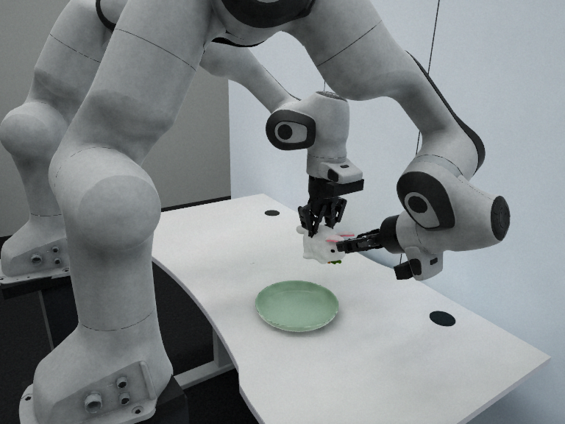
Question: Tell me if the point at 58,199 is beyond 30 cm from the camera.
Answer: yep

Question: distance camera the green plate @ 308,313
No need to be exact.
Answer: roughly 101 cm

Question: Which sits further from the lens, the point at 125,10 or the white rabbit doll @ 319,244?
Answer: the white rabbit doll @ 319,244

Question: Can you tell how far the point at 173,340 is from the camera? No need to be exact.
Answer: roughly 205 cm

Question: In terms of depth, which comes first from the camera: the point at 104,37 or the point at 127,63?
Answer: the point at 127,63

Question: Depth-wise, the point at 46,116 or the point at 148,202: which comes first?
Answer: the point at 148,202

